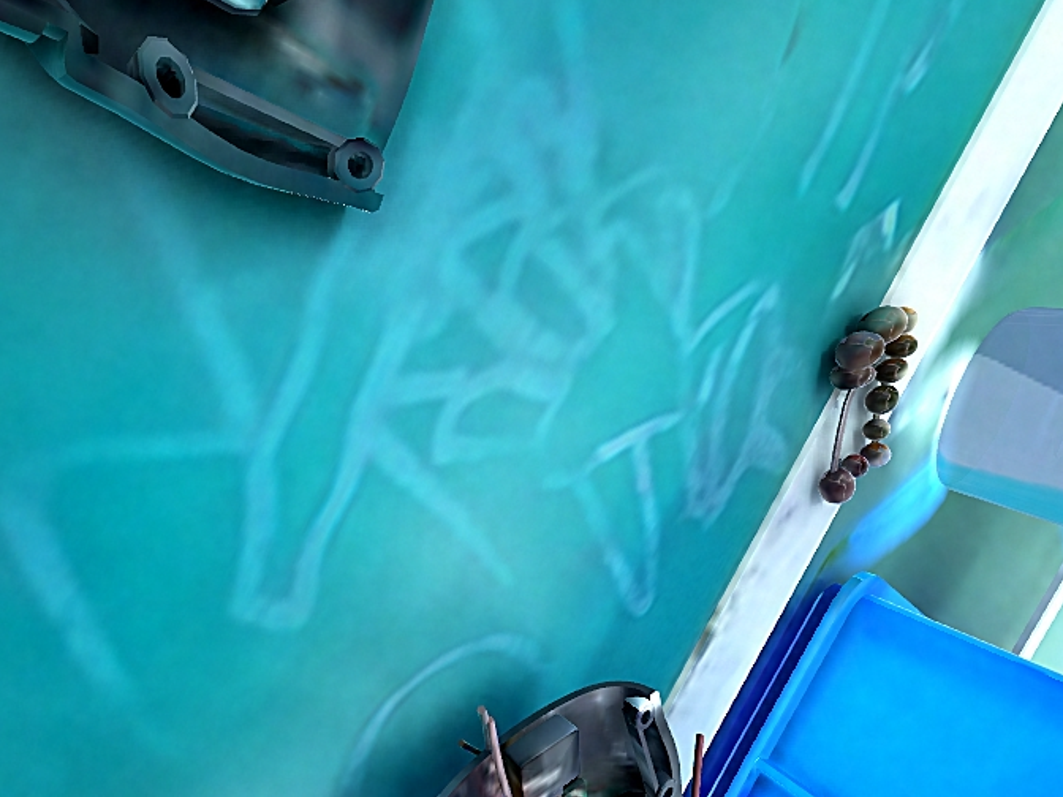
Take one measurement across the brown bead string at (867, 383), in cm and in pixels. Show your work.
True size ≈ 5.1 cm
Edge pixels: (838, 504), (887, 305)
Apparent size = sqrt((887 - 838)^2 + (504 - 305)^2) = 205 px
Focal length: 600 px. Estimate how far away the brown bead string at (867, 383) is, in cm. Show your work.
Distance from the camera = focal length * true size / apparent size = 600 * 5.1 / 205 = 14.9 cm
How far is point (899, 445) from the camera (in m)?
0.203
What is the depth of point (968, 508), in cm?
26.9
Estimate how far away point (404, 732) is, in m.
0.110
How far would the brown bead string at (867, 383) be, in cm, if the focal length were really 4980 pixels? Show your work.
Distance from the camera = focal length * true size / apparent size = 4980 * 5.1 / 205 = 123.9 cm
